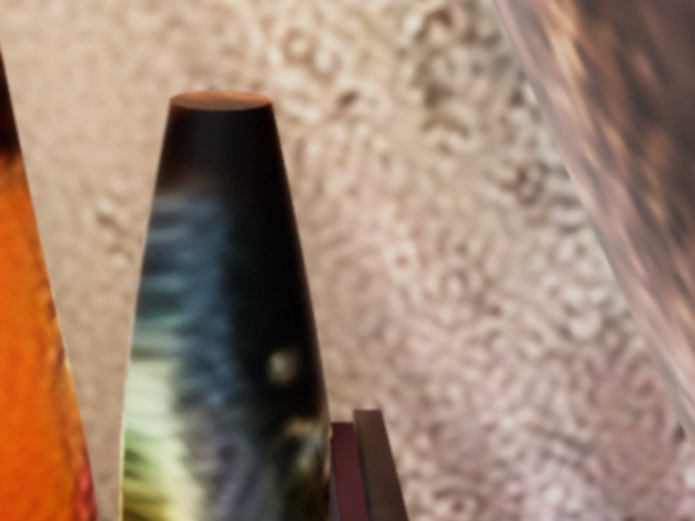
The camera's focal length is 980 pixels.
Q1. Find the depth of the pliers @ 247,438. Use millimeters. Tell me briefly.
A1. From the lens, the pliers @ 247,438 is about 111 millimeters away.

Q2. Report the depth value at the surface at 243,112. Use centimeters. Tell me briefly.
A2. Seen from the camera, the surface at 243,112 lies at a depth of 10.0 centimeters.

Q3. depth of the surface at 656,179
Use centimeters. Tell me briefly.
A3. The camera is separated from the surface at 656,179 by 11.6 centimeters.

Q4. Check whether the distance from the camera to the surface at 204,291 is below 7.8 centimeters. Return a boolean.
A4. false

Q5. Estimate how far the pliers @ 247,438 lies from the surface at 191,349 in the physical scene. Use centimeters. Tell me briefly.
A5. distance from the surface at 191,349 to the pliers @ 247,438 is roughly 1.2 centimeters

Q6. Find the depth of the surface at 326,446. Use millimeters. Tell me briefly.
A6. The surface at 326,446 is at a depth of 118 millimeters.

